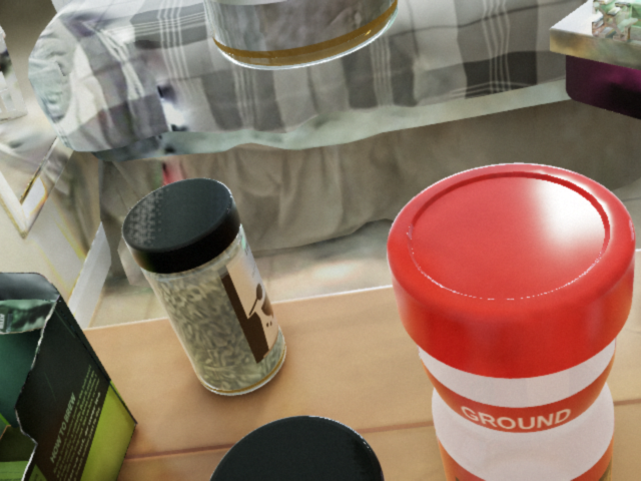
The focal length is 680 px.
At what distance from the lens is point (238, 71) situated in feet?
4.481

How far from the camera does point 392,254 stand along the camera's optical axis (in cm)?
15.6

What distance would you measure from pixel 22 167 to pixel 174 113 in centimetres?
49.9

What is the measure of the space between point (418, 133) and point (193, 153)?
0.514 meters

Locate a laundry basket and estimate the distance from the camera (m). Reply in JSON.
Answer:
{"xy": [3, 91], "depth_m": 1.827}

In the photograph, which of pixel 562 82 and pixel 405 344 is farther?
pixel 562 82

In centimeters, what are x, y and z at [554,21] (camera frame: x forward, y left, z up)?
(128.7, -43.9, 41.1)

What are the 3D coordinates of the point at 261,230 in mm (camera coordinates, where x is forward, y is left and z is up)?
(1735, 149, 24)

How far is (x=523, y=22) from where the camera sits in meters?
1.286

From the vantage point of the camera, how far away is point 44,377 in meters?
0.237

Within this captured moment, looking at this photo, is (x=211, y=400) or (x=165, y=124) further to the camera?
(x=165, y=124)

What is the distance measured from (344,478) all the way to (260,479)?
0.021m

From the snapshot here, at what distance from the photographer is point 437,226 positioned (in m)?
0.161

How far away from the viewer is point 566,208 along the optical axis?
156 mm

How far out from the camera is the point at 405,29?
1305mm

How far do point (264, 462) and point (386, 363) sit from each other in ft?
0.452

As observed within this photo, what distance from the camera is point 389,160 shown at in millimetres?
1584
